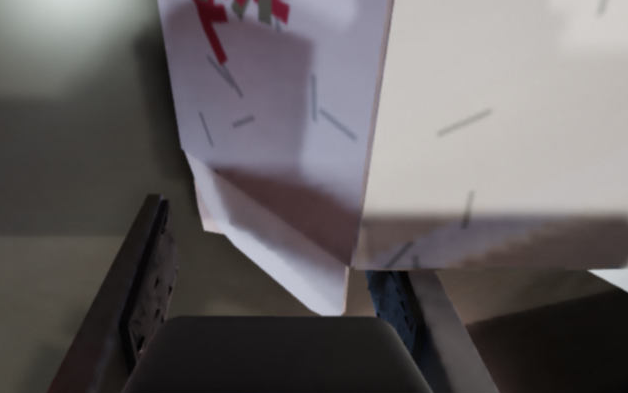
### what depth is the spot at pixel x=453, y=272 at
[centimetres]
Somewhere near 17.4 centimetres.

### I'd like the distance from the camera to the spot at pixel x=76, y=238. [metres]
Its depth is about 0.151 metres.

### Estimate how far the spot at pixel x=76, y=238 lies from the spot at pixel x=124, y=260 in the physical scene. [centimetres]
~6.5 centimetres

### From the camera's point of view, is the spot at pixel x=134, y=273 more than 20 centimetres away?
no

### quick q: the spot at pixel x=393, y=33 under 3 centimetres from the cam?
no

